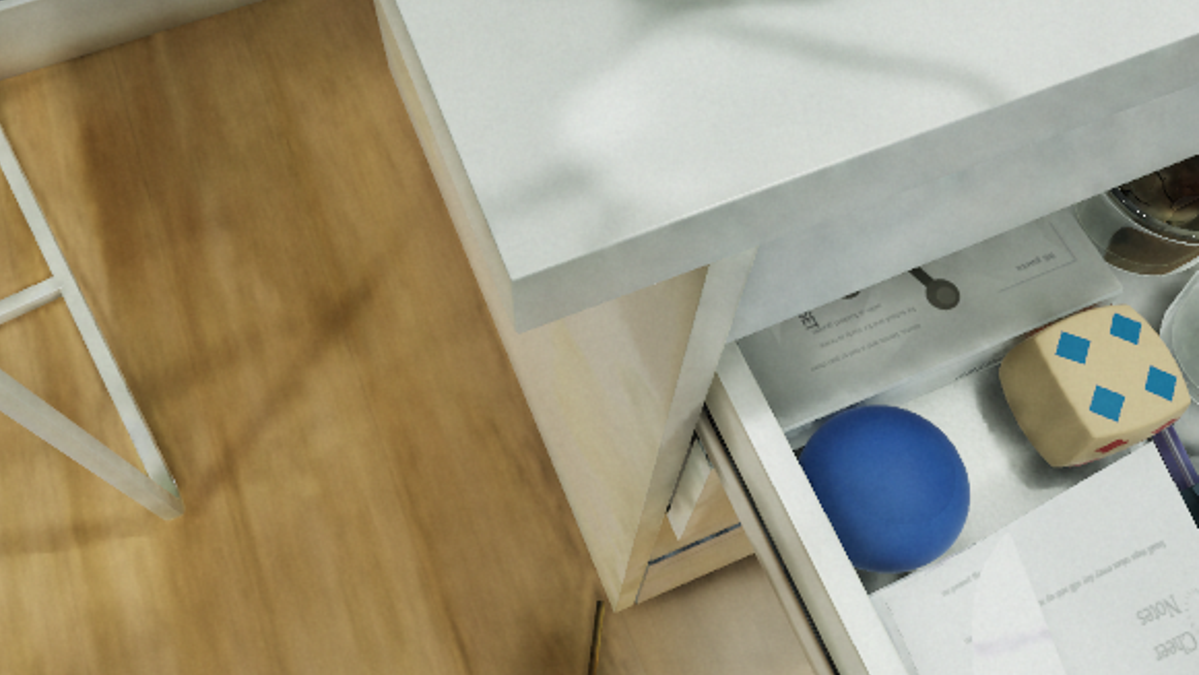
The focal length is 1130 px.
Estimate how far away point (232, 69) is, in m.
1.203
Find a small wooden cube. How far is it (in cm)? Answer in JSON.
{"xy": [1115, 389], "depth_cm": 44.3}
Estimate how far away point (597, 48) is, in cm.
28.8
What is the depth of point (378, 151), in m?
1.150
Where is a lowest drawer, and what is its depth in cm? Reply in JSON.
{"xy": [673, 570], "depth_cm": 84.0}
